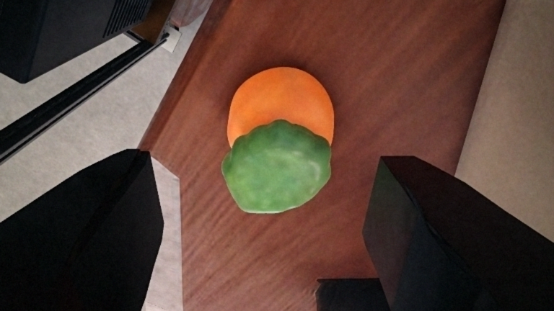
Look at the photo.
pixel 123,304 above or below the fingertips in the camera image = below
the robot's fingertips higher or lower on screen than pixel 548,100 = lower
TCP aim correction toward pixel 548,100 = right 7.1 cm, up 1.1 cm
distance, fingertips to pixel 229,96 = 6.0 cm
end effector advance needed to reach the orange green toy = 1.5 cm
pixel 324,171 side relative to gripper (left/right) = right
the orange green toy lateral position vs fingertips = right 0.8 cm
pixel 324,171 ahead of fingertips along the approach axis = 1.5 cm
